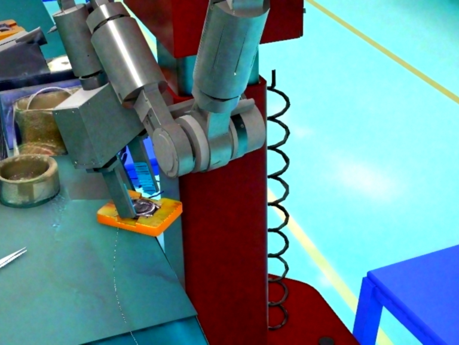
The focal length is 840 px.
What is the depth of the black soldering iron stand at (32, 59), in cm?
133.1
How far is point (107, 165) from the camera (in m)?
1.055
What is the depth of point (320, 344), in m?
1.491
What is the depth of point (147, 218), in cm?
111.7
